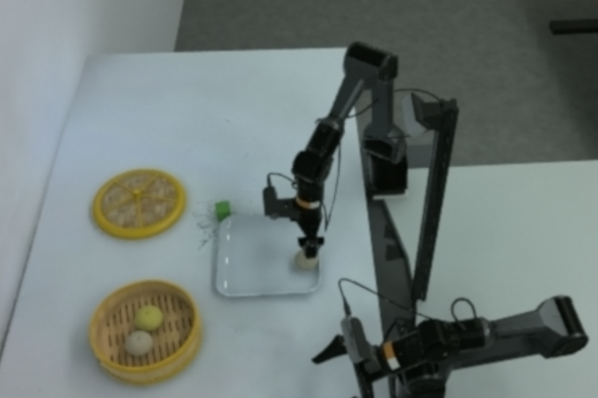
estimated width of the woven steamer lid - 0.21 m
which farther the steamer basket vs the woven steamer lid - the woven steamer lid
